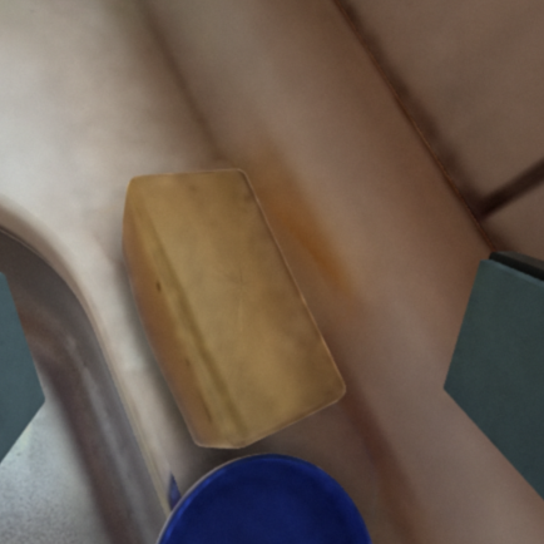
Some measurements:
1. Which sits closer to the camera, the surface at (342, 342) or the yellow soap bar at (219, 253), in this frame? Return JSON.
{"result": "yellow soap bar at (219, 253)"}
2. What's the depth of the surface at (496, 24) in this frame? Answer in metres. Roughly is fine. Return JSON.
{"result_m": 0.12}
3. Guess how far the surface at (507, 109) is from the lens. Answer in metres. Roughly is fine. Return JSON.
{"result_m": 0.12}
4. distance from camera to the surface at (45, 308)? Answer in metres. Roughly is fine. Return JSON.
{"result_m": 0.20}
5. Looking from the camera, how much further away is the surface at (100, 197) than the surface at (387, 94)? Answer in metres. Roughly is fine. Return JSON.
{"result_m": 0.02}
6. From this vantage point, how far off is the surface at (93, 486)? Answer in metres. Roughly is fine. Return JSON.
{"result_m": 0.20}
